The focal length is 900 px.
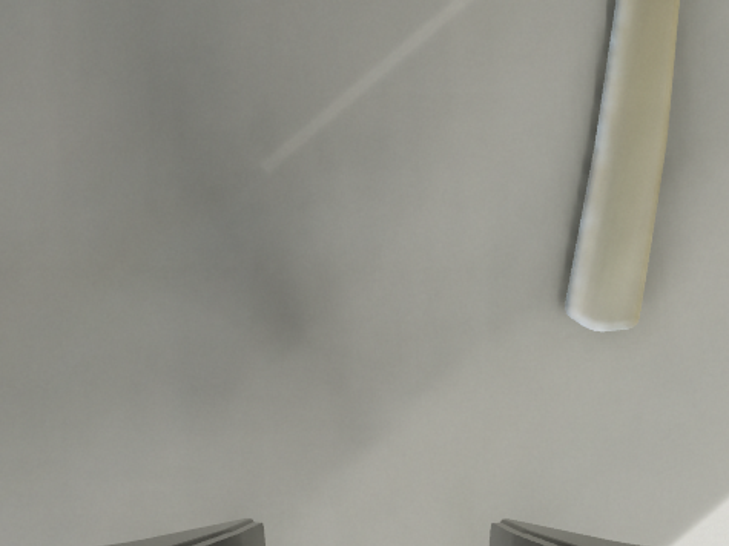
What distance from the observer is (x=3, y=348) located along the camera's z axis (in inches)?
5.77

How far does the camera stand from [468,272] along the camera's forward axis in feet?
0.473

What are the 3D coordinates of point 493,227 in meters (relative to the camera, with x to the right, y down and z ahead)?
(0.021, -0.007, 0.143)

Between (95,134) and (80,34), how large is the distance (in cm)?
1.6

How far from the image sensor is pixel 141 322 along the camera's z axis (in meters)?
0.146

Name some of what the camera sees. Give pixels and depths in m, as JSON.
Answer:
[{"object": "plastic knife", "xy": [656, 3], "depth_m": 0.136}]

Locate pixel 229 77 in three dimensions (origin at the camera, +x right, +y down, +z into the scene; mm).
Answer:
(-21, -31, 142)

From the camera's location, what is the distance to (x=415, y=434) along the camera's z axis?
0.147m

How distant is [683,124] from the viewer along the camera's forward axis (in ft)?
0.464

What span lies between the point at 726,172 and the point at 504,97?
38 mm

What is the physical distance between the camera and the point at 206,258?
0.475ft

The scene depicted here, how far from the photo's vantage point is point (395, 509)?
14.8 centimetres

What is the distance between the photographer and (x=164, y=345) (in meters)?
0.146

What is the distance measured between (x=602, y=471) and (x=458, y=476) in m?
0.024

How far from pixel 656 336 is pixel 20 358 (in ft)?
0.338
